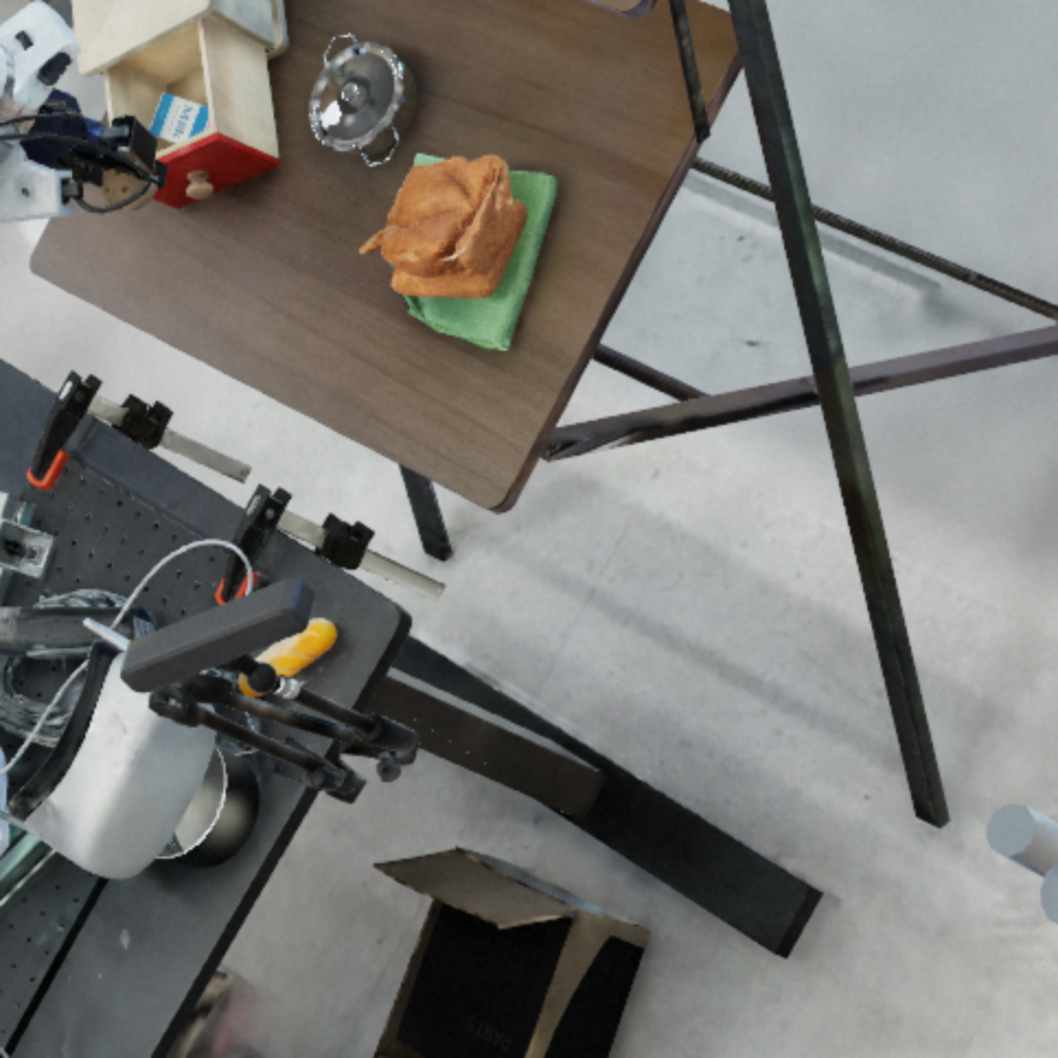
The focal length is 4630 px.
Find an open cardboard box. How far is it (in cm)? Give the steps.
Position in the image: (518, 984)
Edges: (414, 951), (643, 951)
Apparent span = 643 - 414 = 229 px
Physical span ≈ 21.4 cm
Distance = focal length × physical span / apparent span = 4630 × 21.4 / 229 = 432.7 cm
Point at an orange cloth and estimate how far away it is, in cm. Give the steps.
Position in the image: (472, 231)
Edges: (411, 295), (499, 155)
Apparent span = √((499 - 411)² + (295 - 155)²) = 165 px
Physical span ≈ 13.7 cm
Distance = focal length × physical span / apparent span = 4630 × 13.7 / 165 = 384.4 cm
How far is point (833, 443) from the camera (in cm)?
394.9
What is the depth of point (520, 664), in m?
4.57
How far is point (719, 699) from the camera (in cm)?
439.6
